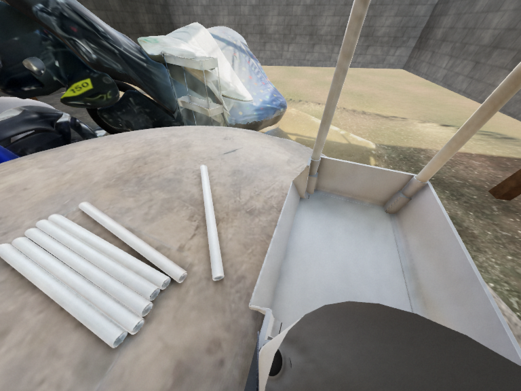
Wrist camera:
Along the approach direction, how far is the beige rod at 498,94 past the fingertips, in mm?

Roughly 109 millimeters.

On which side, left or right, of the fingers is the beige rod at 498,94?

Right, as far as I can tell.

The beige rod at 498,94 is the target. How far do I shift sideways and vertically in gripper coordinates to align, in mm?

Go 224 millimeters right and 150 millimeters up.

